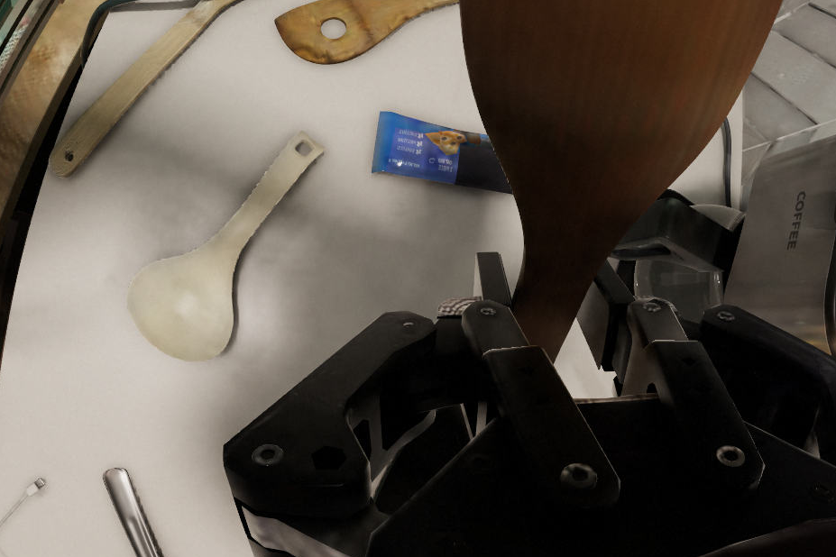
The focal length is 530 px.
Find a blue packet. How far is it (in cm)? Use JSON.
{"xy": [452, 159], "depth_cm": 41.1}
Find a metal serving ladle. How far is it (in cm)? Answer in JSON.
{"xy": [119, 493], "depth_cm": 31.1}
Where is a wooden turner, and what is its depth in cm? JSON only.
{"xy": [362, 25], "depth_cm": 41.1}
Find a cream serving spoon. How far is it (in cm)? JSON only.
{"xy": [178, 296], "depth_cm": 34.9}
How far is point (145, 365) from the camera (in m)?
0.34
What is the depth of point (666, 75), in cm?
9.1
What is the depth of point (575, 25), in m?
0.09
